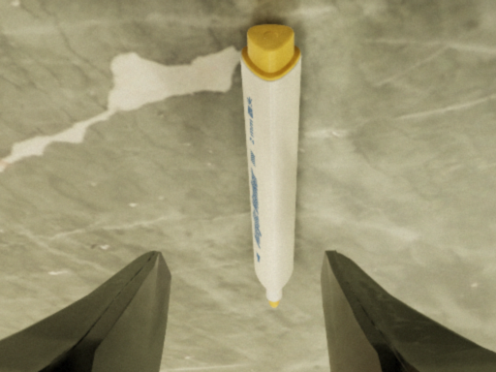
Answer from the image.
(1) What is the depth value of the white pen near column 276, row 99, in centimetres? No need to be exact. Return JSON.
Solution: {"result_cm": 13}
